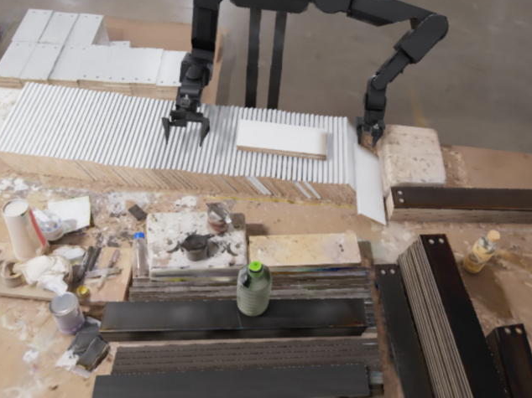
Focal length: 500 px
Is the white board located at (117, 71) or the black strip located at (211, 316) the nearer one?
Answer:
The black strip
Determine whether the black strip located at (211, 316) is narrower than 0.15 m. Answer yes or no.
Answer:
Yes
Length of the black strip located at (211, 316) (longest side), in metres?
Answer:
0.65 m
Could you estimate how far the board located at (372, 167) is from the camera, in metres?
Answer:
1.76 m
